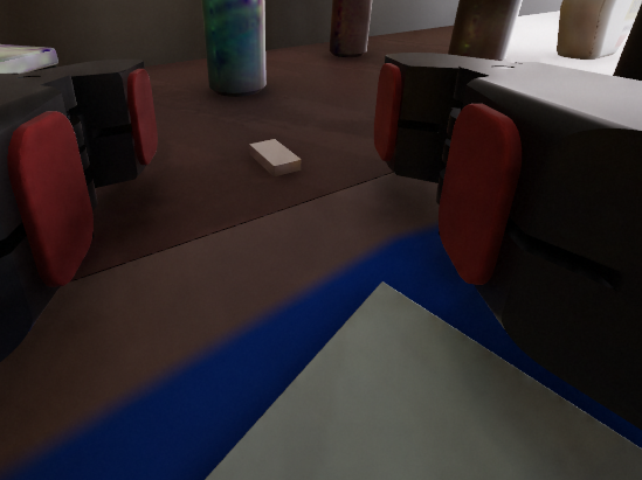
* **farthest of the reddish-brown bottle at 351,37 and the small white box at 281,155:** The reddish-brown bottle
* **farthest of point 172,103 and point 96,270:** Point 172,103
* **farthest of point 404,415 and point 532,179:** Point 404,415
